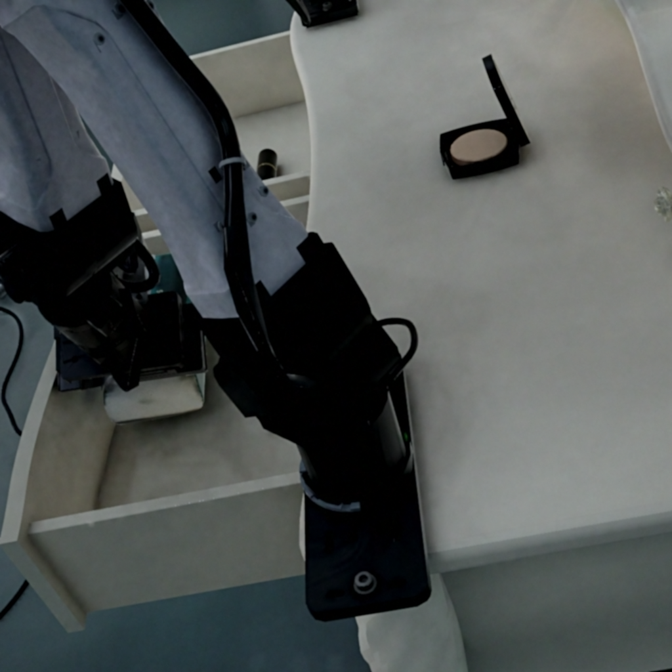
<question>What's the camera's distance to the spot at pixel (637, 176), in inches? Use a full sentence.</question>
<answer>Looking through the camera, the spot at pixel (637, 176) is about 30.5 inches away.</answer>
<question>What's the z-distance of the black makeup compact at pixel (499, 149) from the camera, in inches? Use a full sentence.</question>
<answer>In camera coordinates, the black makeup compact at pixel (499, 149) has a depth of 32.8 inches.</answer>
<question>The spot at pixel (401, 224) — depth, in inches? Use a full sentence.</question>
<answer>Measured from the camera, the spot at pixel (401, 224) is 31.7 inches away.</answer>
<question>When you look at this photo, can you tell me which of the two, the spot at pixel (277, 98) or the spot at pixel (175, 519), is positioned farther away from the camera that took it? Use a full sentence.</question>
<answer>Given the spot at pixel (277, 98) and the spot at pixel (175, 519), the farther one from the lens is the spot at pixel (277, 98).</answer>
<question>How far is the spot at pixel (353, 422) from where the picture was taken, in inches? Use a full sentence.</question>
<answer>The range from the camera to the spot at pixel (353, 422) is 21.3 inches.</answer>
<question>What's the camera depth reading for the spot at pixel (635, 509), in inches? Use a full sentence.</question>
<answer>Relative to the camera, the spot at pixel (635, 509) sits at a depth of 21.5 inches.</answer>
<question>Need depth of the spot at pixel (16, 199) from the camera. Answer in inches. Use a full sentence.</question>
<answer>From where the picture was taken, the spot at pixel (16, 199) is about 23.5 inches away.</answer>
